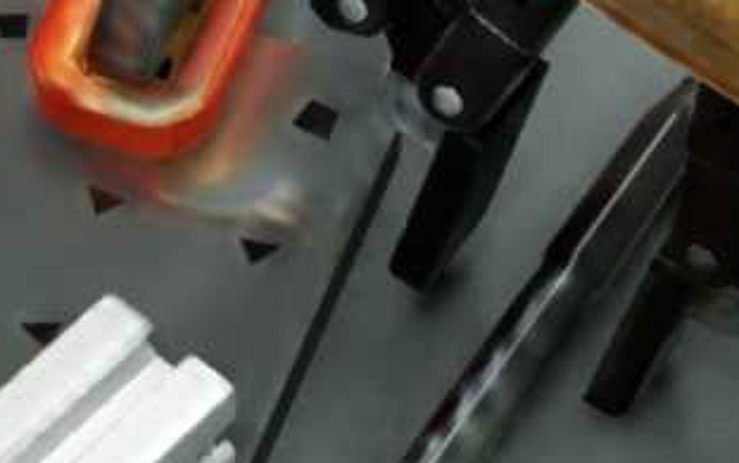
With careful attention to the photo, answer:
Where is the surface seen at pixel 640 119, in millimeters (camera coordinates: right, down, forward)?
(42, -17, 773)

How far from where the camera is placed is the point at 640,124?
0.771 metres

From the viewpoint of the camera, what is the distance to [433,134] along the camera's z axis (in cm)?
72.9

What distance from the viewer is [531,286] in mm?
754

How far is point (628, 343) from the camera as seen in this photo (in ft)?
2.395

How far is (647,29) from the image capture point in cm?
56.9

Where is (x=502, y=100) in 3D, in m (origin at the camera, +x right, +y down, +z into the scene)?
(0.019, -0.019, 0.726)

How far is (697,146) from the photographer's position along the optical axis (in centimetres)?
69.0

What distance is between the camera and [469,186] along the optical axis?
0.728 meters

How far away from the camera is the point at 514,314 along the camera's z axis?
75.0cm

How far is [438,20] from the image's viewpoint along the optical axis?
71.4cm
